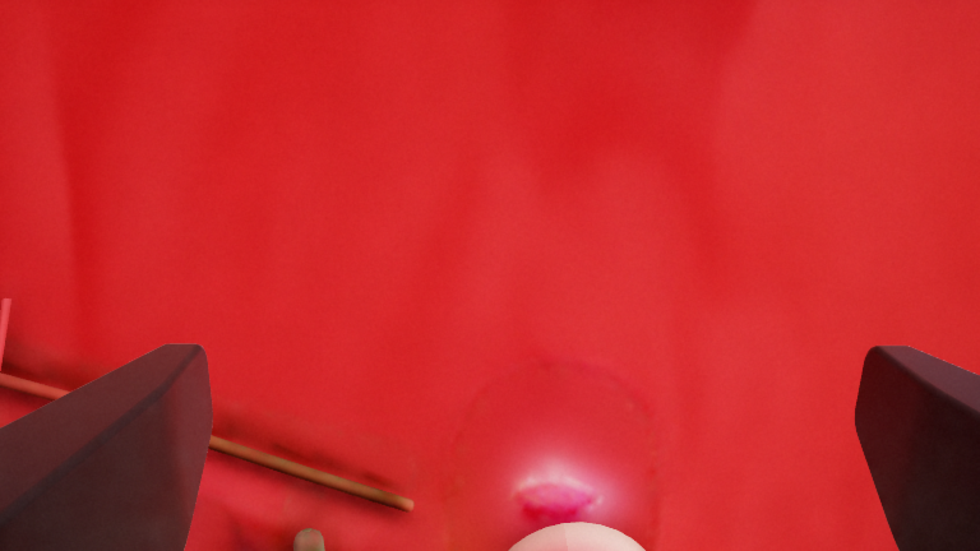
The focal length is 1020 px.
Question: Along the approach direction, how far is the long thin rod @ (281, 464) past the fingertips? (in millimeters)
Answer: 64 mm

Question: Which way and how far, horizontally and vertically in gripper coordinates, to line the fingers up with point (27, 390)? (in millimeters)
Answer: 89 mm left, 38 mm down

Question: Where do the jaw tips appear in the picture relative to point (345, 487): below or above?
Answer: above

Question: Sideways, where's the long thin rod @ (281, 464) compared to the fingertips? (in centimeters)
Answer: 4.3 cm left

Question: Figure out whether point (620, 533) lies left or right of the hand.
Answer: right

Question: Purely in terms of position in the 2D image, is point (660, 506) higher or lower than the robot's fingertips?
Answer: lower

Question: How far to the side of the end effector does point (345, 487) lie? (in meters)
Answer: 0.031 m left

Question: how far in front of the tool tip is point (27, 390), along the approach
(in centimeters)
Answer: 6.8 cm

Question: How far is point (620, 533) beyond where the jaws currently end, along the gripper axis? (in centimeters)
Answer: 6.1 cm

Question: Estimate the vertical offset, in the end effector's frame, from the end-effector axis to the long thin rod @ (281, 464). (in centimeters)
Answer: 5.3 cm down

